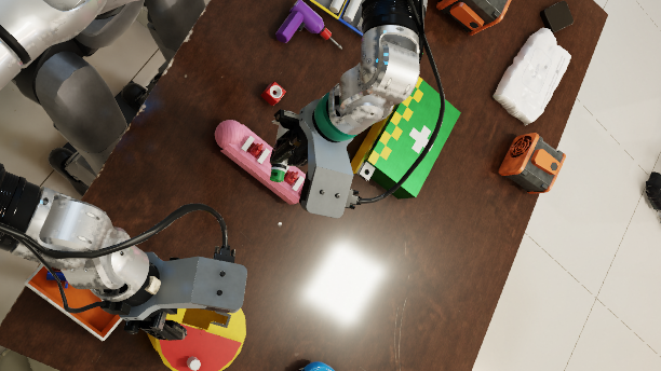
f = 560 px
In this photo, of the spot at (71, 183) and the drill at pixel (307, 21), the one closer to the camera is the drill at pixel (307, 21).
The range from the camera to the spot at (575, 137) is 223.0 cm.
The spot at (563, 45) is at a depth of 119.4 cm.
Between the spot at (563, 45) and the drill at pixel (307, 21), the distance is 60.1 cm.
